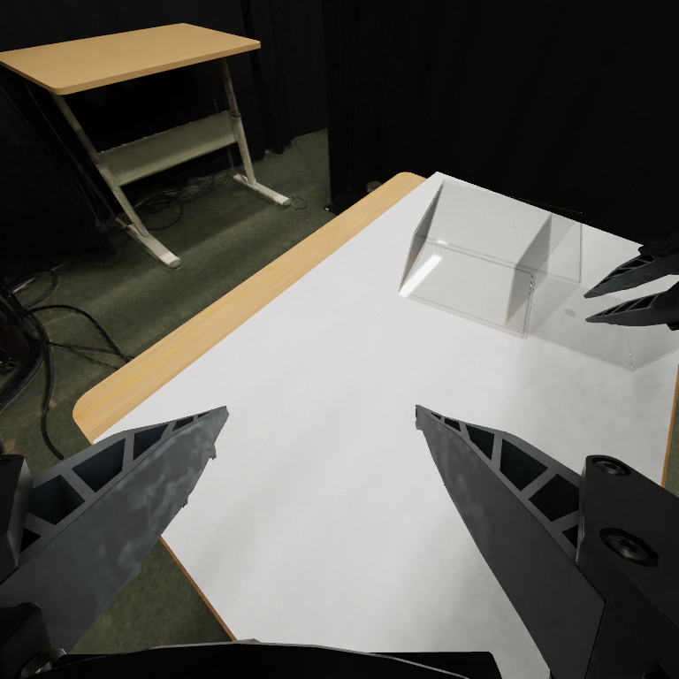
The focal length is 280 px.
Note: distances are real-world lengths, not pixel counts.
pixel (518, 56)–pixel (126, 240) distance	2.026 meters
pixel (662, 245)–pixel (336, 275) distance	0.377 meters
pixel (394, 22)–pixel (452, 30) distance	0.300 meters
farther target (pixel (126, 240), pixel (224, 547))	Pixel (126, 240)
pixel (662, 245) depth from viewpoint	0.284 meters
farthest of pixel (452, 30) and pixel (336, 275)	Pixel (452, 30)
pixel (518, 56) depth from viewpoint	1.110 meters
camera-to-pixel (394, 22) distance	1.310 meters
